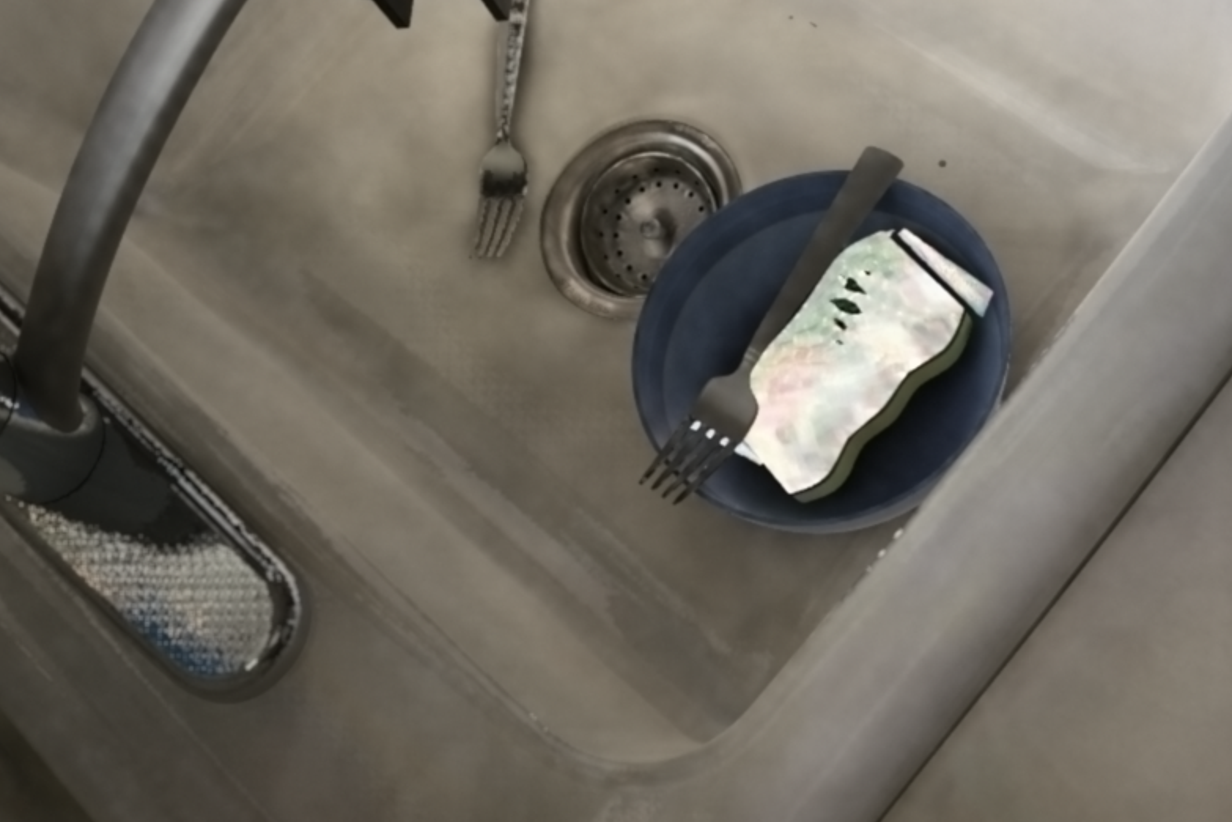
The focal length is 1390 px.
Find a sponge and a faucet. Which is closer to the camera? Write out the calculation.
Sponge: pixel (856, 311), depth ≈ 63.4 cm
Faucet: pixel (232, 651), depth ≈ 47.1 cm
Depths: 47.1 < 63.4
Closer: faucet
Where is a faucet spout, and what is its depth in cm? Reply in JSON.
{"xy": [109, 197], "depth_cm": 42.9}
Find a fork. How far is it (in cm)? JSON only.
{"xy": [497, 185], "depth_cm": 75.6}
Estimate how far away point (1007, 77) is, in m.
0.688
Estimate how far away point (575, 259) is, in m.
0.753
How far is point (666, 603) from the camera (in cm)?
65.0
